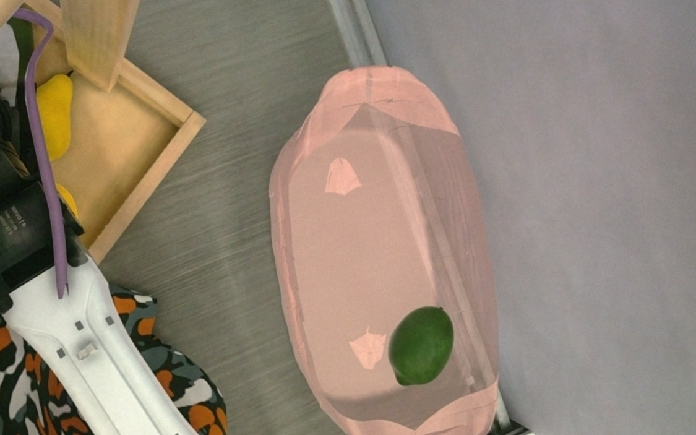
> Looking at this photo, what's the depth of the point at x=236, y=333? Answer in metres. Answer in a sentence.
The point at x=236, y=333 sits 0.81 m from the camera.
> Checking: how far is the point at x=215, y=109 from my camera right now? Answer in metres. Answer in a sentence.
The depth of the point at x=215, y=109 is 0.81 m.
> hey which is further back, the point at x=148, y=149 or the point at x=66, y=23
Answer in a sentence.
Of the point at x=148, y=149 and the point at x=66, y=23, the one sitting further away is the point at x=148, y=149.
> How far does the point at x=211, y=25 lie from the point of view of this shot? Answer in metres. Answer in a sentence.
From the viewpoint of this photo, the point at x=211, y=25 is 0.81 m away.
> For this image, determine the depth of the point at x=150, y=353. Answer in metres. Answer in a sentence.
The camera's distance to the point at x=150, y=353 comes out to 0.74 m.
> What's the distance from my viewpoint to the point at x=293, y=91? Answer in metres. Answer in a sentence.
Relative to the camera, the point at x=293, y=91 sits at a depth of 0.83 m.
> Find the real distance, not the image one, between the point at x=150, y=353 and the point at x=66, y=23. Answer in metres. Answer in a sentence.
Taking depth into account, the point at x=150, y=353 and the point at x=66, y=23 are 0.33 m apart.
